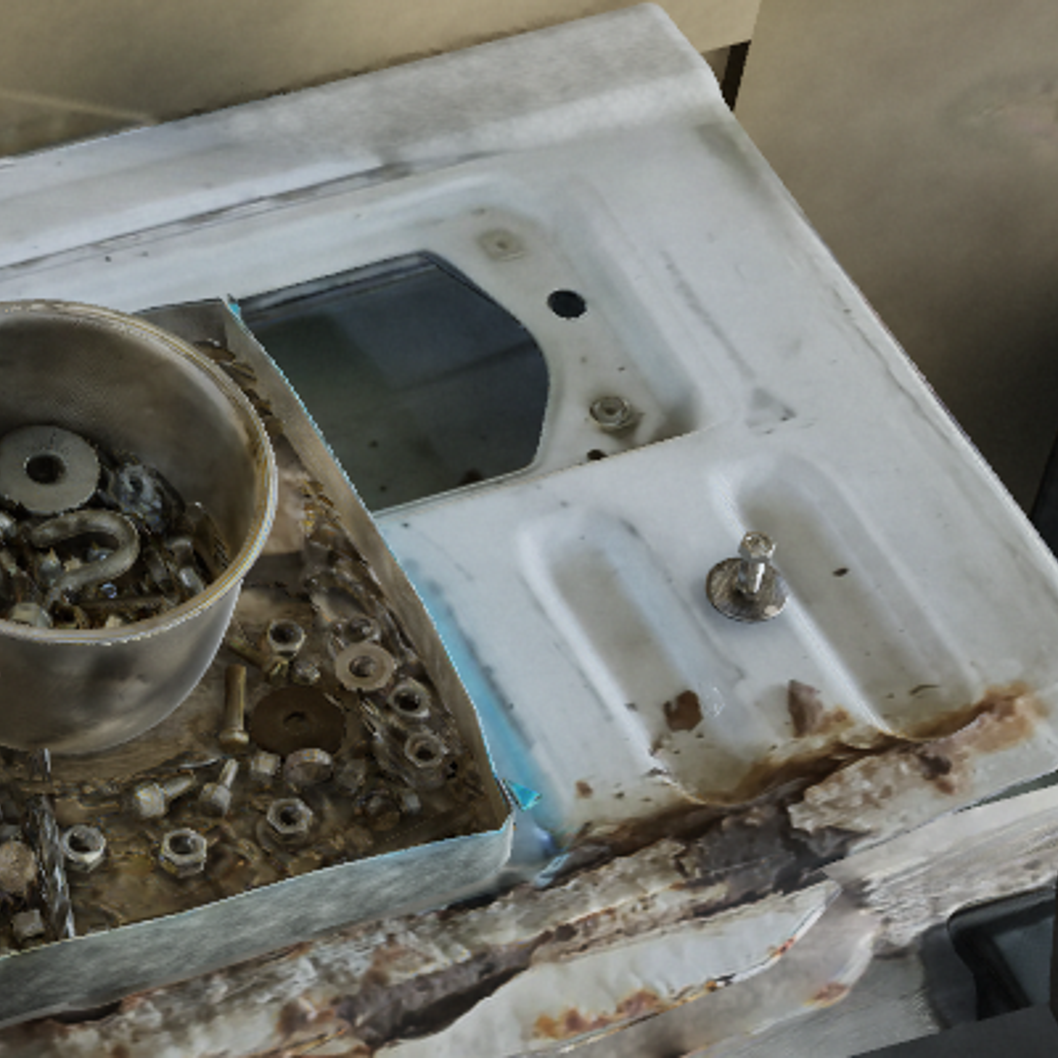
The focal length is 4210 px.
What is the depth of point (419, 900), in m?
1.357
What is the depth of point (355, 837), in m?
1.368
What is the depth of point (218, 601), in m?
1.319
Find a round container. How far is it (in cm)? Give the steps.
Pixel: (120, 403)
Opposite edges: (6, 301), (137, 734)
Span in pixels = sqrt((137 - 6)**2 + (734 - 301)**2) = 452 px
Actual span ~ 14.6 cm
Distance from the camera = focal length * actual span / span in pixels = 4210 * 14.6 / 452 = 136.0 cm
